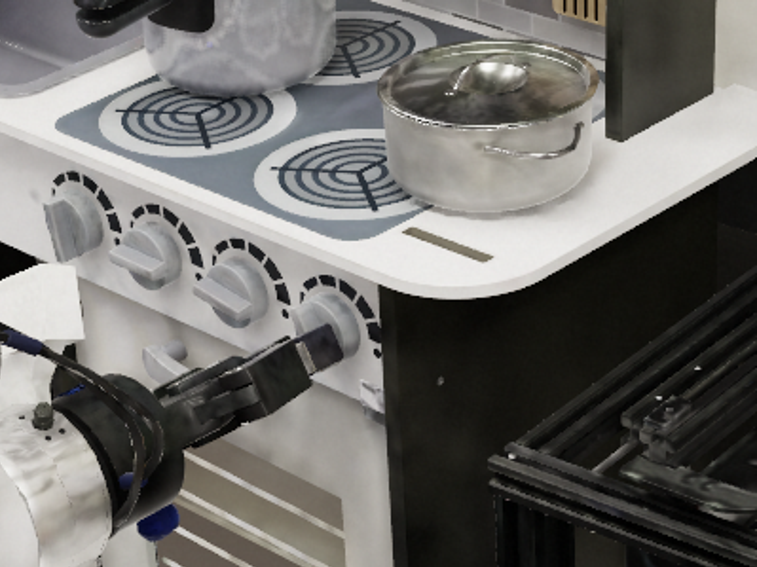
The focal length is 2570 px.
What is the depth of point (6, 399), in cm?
128.9
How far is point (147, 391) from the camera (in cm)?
129.6
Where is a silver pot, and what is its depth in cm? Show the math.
Location: (486, 167)
Endpoints: (385, 141), (589, 158)
Size in the image = sqrt((589 - 385)**2 + (158 - 141)**2) = 205 px
True size ~ 11.1 cm
Depth = focal length * true size / size in the image = 2570 * 11.1 / 205 = 139.2 cm
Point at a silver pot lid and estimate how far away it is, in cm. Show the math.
Location: (424, 80)
Endpoints: (379, 82), (599, 82)
Size in the image = 599 - 379 = 220 px
True size ~ 11.9 cm
Depth = focal length * true size / size in the image = 2570 * 11.9 / 220 = 139.0 cm
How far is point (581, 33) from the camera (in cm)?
156.1
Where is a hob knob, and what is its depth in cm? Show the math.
Location: (147, 268)
Endpoints: (125, 234), (178, 277)
Size in the image = sqrt((178 - 125)**2 + (277 - 234)**2) = 68 px
True size ~ 4.0 cm
Depth = focal length * true size / size in the image = 2570 * 4.0 / 68 = 151.2 cm
